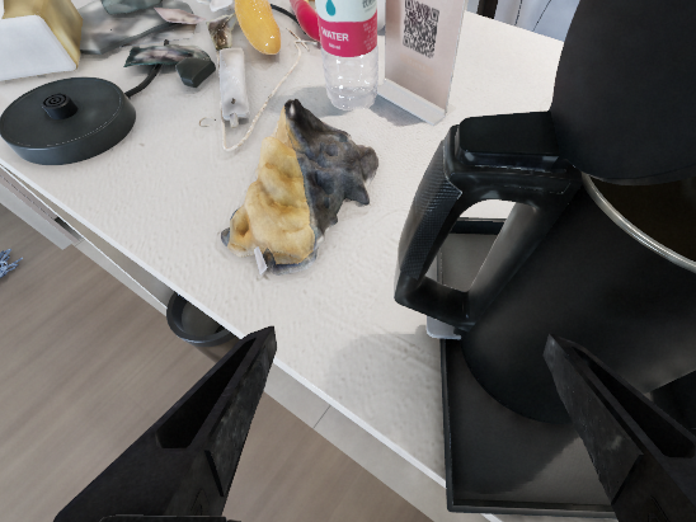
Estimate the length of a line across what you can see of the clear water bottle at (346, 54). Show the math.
Physical size ≈ 6.2 cm
Edge pixels: (321, 55), (378, 53)
Apparent size = √((378 - 321)² + (55 - 53)²) = 57 px
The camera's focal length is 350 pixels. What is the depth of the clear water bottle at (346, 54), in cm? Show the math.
Depth = focal length × physical size / apparent size = 350 × 6.2 / 57 = 38.1 cm
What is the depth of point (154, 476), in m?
0.065
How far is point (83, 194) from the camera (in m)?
0.360
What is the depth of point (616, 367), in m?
0.162
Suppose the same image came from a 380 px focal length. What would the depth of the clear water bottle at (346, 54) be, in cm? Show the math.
Depth = focal length × physical size / apparent size = 380 × 6.2 / 57 = 41.3 cm
